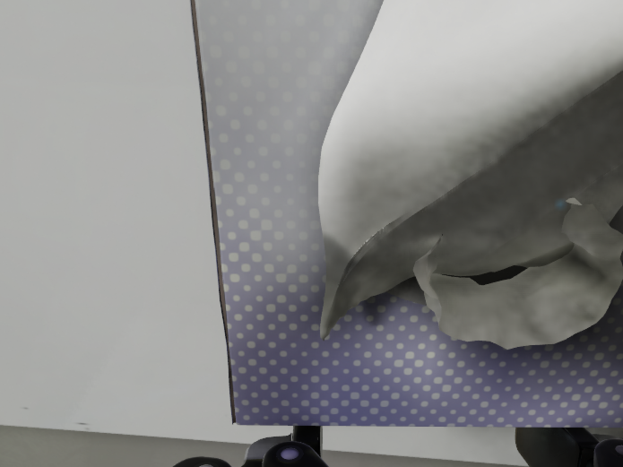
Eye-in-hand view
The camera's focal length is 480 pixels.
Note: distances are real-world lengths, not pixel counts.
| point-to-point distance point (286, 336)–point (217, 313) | 154 millimeters |
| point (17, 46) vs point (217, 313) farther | point (217, 313) |
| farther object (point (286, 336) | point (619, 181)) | point (286, 336) |
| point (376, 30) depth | 71 millimeters |
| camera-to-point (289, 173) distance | 97 millimeters |
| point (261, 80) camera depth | 91 millimeters |
